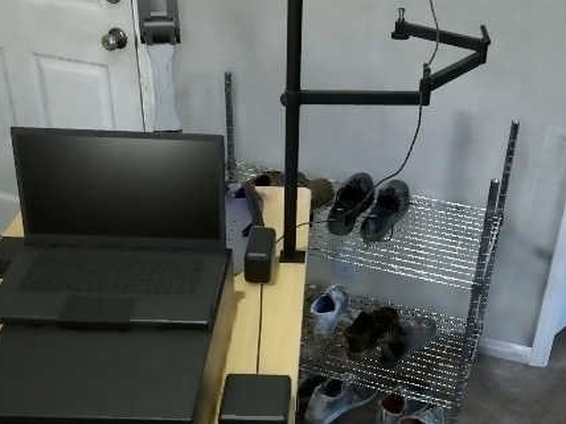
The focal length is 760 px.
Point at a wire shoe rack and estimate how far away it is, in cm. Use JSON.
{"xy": [479, 288], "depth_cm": 196.6}
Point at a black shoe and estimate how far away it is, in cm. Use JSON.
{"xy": [377, 226], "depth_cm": 208.0}
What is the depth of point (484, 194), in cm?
233.3
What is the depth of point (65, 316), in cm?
122.8
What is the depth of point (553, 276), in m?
2.393
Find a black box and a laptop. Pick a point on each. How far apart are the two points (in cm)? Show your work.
Black box: pixel (253, 403), depth ≈ 120.0 cm
Laptop: pixel (173, 180), depth ≈ 135.6 cm
Gap in the image plane ≈ 40.2 cm
Depth gap = 135.6 - 120.0 = 15.6 cm
Distance = √(gap in the image plane² + depth gap²) = √(40.2² + 15.6²) = 43.1 cm
